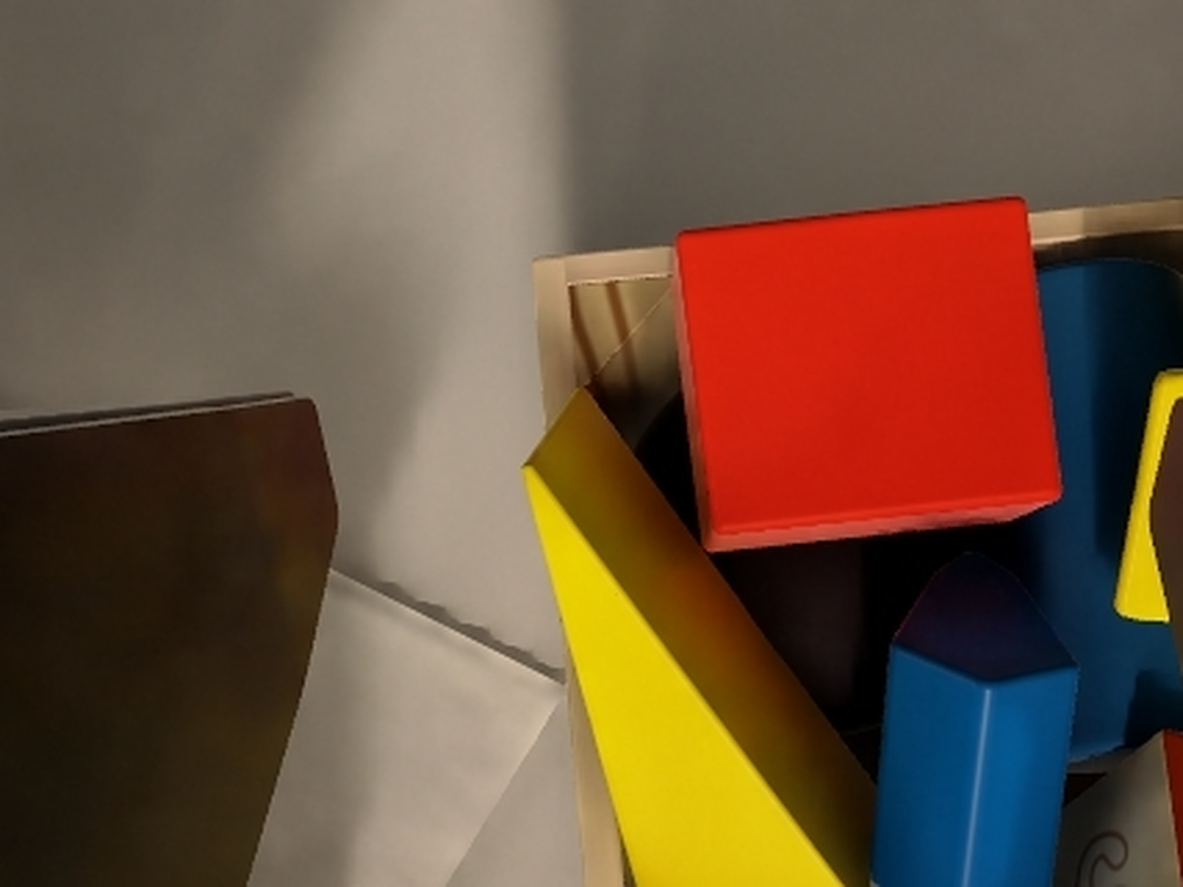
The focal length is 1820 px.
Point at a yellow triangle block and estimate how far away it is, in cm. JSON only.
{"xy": [669, 638], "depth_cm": 20.0}
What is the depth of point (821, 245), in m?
0.200
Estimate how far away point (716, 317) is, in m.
0.199
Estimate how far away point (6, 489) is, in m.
0.070
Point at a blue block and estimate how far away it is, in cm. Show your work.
Position in the image: (987, 677)
Edges: (884, 715), (1071, 732)
Size in pixels = √((1071 − 884)² + (732 − 715)²) = 188 px
Actual size ≈ 2.1 cm
Depth = focal length × actual size / size in pixels = 1820 × 2.1 / 188 = 20.3 cm
